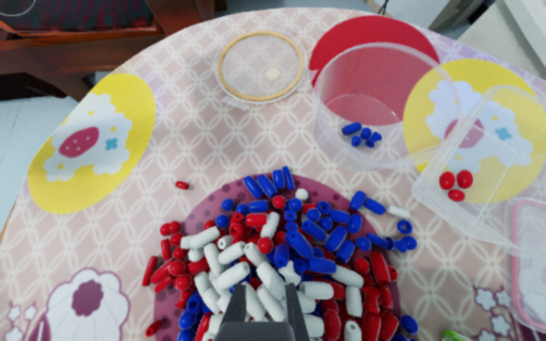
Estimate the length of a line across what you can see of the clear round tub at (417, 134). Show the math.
Real size ≈ 15.5 cm
Opposite edges: (313, 109), (461, 103)
Size in pixels = √((461 - 313)² + (109 - 103)²) = 148 px
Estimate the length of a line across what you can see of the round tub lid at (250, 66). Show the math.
Real size ≈ 15.7 cm
Opposite edges: (216, 78), (304, 49)
Size in pixels = √((304 - 216)² + (78 - 49)²) = 93 px
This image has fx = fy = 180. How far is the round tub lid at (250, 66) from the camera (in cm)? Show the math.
Distance from the camera = focal length · real size / size in pixels = 180 · 15.7 / 93 = 30.4 cm
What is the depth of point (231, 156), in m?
0.257
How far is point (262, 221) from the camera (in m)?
0.198
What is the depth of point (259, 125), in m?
0.269
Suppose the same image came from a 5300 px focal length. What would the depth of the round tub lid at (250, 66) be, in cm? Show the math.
Distance from the camera = focal length · real size / size in pixels = 5300 · 15.7 / 93 = 894.7 cm
